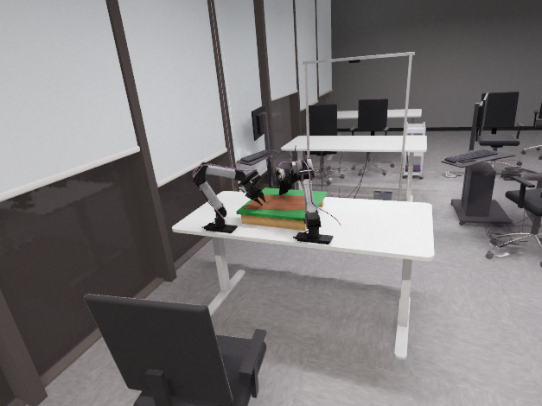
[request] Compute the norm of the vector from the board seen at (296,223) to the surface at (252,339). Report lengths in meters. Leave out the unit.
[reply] 0.87
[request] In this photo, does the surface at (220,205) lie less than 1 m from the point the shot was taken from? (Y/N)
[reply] N
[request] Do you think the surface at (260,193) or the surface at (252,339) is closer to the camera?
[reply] surface at (252,339)
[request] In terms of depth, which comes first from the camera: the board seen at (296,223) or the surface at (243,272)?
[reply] board seen at (296,223)
